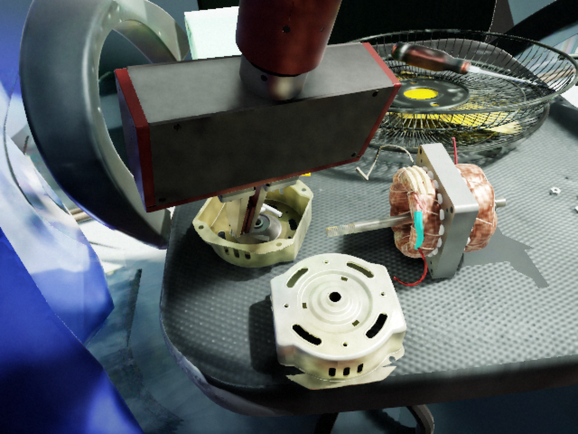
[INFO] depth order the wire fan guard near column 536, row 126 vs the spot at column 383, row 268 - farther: The wire fan guard near column 536, row 126
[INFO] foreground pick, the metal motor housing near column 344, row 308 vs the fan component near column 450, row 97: The metal motor housing
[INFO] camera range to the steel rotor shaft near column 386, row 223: 0.33 m
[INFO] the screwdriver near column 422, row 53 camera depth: 0.53 m
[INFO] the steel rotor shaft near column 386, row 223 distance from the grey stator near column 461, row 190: 0.06 m
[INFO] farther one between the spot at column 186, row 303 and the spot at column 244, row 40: The spot at column 186, row 303
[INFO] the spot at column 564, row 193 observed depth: 0.40 m
